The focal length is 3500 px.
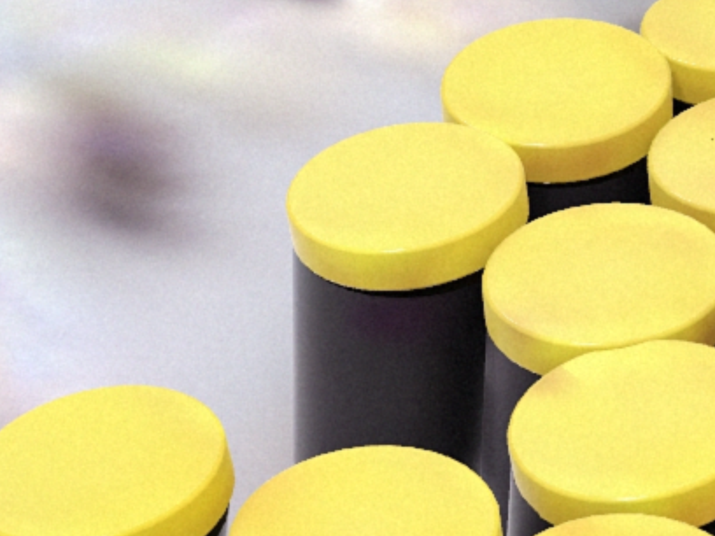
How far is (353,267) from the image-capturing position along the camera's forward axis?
0.456m

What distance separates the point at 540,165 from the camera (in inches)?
18.67

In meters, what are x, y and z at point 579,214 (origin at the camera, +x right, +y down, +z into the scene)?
(0.029, -0.007, 0.459)

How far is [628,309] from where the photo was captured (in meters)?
0.440

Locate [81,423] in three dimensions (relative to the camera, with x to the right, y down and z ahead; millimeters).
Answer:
(-34, 19, 427)

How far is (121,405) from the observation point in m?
0.428

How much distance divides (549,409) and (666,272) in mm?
30

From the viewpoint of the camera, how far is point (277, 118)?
0.578m

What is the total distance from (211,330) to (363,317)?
0.237ft

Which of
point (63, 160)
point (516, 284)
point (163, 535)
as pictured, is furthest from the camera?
point (63, 160)

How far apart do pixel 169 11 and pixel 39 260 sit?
76 mm

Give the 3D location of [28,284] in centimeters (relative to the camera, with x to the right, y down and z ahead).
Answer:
(-5.1, 0.3, 54.1)

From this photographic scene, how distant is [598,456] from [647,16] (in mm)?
101

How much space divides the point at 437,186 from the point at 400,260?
0.015m

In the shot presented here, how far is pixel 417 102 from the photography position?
580 millimetres

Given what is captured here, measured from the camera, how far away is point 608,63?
0.487 m

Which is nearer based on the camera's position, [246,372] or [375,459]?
[375,459]

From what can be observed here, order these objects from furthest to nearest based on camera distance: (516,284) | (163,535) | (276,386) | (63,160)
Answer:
(63,160) > (276,386) > (516,284) > (163,535)

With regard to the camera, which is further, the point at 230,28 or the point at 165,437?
the point at 230,28

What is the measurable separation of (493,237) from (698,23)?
0.059m

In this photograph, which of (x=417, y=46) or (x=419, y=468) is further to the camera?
(x=417, y=46)

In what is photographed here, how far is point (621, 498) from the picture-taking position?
0.410m

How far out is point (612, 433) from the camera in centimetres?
42.1
